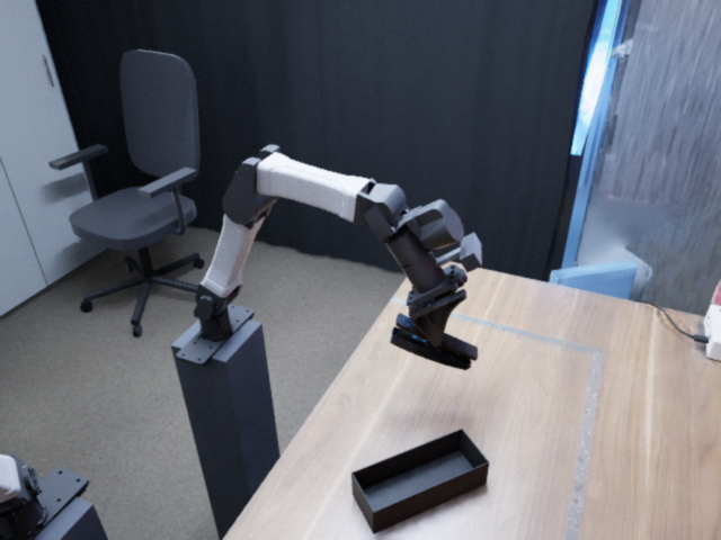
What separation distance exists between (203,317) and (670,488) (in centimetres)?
89.3

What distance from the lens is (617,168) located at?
2382 millimetres

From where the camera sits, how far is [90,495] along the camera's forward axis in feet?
6.371

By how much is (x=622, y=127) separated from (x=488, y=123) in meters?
0.520

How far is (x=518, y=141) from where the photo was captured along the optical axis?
2438 millimetres

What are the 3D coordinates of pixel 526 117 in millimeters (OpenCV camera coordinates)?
(675, -620, 2371)

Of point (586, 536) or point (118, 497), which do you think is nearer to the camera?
point (586, 536)

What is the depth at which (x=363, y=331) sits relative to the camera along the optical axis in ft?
8.696

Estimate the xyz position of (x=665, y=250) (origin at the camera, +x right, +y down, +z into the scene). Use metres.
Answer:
(1.292, -0.084, 2.473)

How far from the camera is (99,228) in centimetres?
250.9

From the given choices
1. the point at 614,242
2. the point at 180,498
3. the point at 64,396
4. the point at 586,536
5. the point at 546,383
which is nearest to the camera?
the point at 586,536

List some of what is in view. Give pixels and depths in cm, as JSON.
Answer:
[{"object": "black box", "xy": [427, 464], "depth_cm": 96.7}, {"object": "black stapler", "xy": [410, 336], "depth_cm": 102.4}]

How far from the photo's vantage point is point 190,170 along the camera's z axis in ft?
8.149

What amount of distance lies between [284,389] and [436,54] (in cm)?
150.2

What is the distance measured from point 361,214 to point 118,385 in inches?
72.69

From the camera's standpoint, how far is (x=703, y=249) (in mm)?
2407

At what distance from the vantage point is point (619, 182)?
241.0 cm

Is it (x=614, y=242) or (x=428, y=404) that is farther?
(x=614, y=242)
